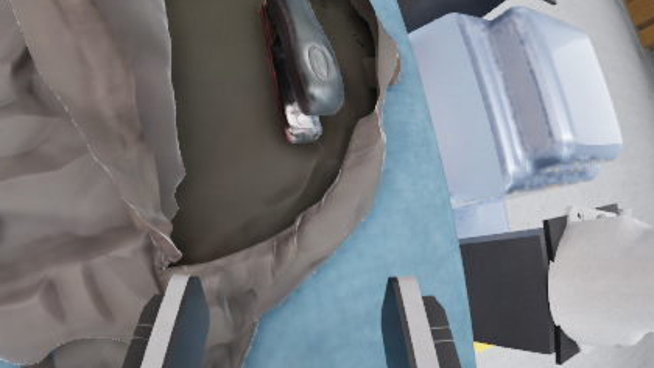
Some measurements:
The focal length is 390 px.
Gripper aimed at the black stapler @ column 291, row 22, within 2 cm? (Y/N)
N.

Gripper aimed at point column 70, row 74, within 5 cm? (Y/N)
N.

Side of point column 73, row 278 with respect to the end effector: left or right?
Left.

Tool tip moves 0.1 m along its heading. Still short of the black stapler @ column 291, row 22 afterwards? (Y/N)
Y.

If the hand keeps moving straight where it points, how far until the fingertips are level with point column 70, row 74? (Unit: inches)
2.1 in.

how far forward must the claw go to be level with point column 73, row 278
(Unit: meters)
0.064 m.

